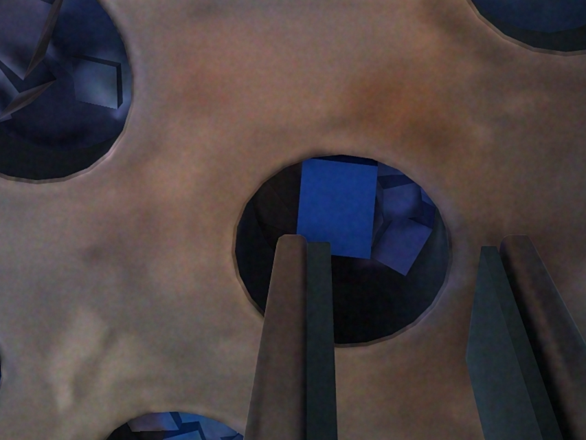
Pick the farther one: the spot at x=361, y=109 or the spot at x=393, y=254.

the spot at x=393, y=254

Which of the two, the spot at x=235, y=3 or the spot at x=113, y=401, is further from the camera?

the spot at x=113, y=401

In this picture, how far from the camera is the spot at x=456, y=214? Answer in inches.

~4.6 in

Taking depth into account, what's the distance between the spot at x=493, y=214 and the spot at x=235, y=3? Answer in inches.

~1.9 in

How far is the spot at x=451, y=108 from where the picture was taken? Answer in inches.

~4.3 in

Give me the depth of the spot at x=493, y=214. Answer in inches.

~4.5 in

